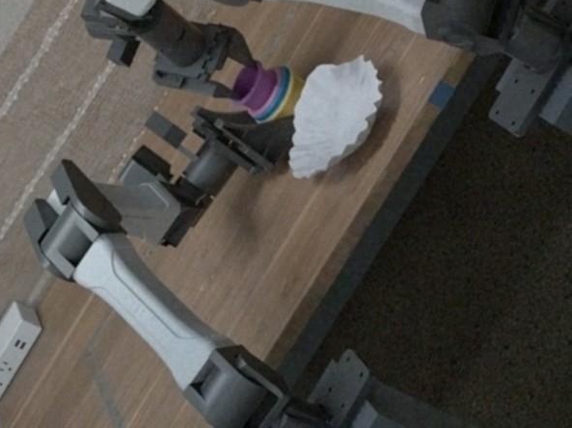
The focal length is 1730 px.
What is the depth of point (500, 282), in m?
3.305
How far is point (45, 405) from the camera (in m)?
2.605
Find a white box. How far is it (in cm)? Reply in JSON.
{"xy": [13, 326], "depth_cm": 275.0}
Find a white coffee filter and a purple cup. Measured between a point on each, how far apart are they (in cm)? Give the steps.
White coffee filter: pixel (348, 120), depth ≈ 218.7 cm
Purple cup: pixel (255, 94), depth ≈ 227.7 cm
Difference in the image plane ≈ 12.0 cm
Depth difference = 227.7 − 218.7 = 9.0 cm
Straight-line distance = √(difference in the image plane² + depth difference²) = √(12.0² + 9.0²) = 15.0 cm
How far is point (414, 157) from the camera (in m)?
3.690
